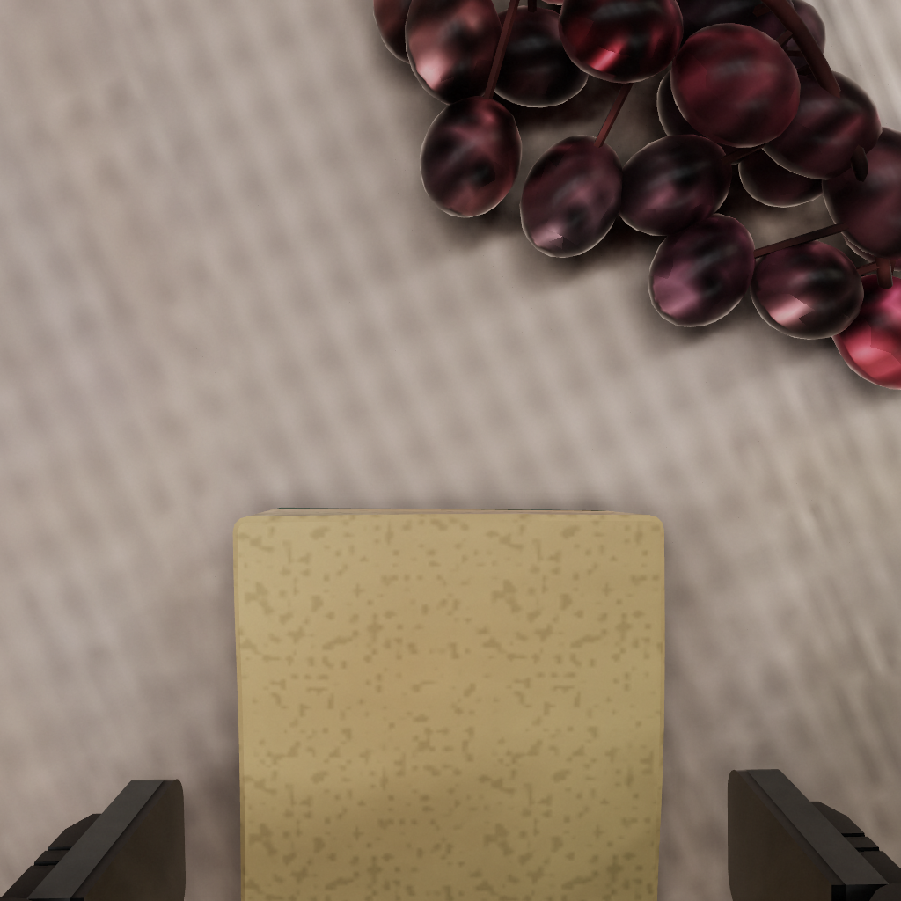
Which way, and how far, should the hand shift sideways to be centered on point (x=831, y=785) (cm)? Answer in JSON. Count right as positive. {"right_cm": 7.2}
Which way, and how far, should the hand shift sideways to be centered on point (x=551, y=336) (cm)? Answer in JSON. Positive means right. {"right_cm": 1.8}
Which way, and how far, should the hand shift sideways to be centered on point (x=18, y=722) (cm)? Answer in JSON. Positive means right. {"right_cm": -8.3}
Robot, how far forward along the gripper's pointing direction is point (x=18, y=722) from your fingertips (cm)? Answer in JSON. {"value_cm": 2.3}
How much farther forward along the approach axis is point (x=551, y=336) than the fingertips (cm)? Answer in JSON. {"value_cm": 2.4}
